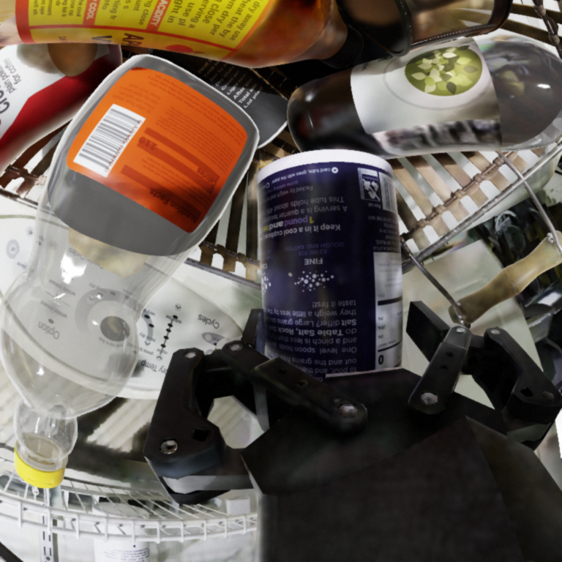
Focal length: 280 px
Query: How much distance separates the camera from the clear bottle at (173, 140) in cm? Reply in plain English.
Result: Around 10.8 cm.
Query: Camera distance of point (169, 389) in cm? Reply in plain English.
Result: It's about 8.6 cm away.
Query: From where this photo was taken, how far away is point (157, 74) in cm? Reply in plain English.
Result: I'd estimate 9.9 cm.
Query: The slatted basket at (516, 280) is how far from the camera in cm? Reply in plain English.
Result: About 14.3 cm from the camera.
